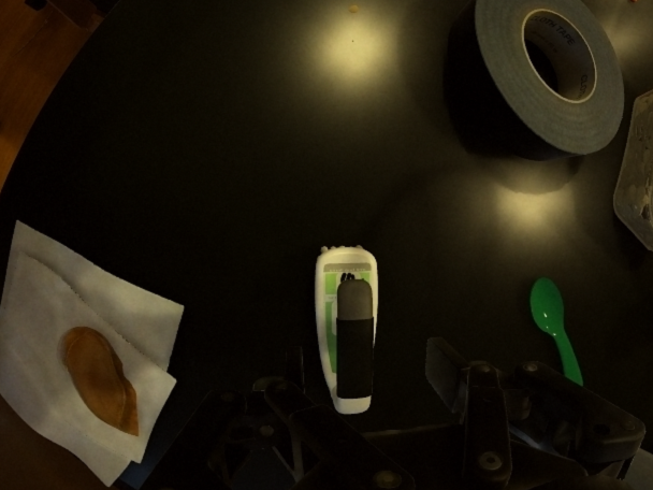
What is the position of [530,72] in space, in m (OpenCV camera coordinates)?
(0.138, -0.116, 0.185)

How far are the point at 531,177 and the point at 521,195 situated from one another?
1.8cm

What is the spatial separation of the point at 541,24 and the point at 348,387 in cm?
30.6

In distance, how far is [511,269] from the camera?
25.0 centimetres

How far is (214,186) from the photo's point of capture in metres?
0.23

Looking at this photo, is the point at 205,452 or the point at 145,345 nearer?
the point at 205,452

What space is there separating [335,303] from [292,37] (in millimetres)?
190

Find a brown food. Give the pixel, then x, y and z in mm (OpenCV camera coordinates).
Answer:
(93, 351), at (-181, 84, 219)

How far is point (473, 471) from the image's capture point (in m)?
0.06

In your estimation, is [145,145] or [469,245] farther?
[469,245]

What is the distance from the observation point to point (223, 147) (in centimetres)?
22.6

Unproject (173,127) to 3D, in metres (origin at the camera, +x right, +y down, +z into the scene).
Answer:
(-0.110, -0.084, 0.221)

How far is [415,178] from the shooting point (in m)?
0.24

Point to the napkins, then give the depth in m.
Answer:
(140, 316), 0.225 m

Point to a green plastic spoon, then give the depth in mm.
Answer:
(551, 308), 253 mm

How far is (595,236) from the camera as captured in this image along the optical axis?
255mm

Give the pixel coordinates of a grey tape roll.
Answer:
(541, 11)

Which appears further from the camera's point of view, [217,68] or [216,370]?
[216,370]

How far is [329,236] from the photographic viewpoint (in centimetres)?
23.7

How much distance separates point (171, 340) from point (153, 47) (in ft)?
0.73

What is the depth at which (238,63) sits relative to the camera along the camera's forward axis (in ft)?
0.72
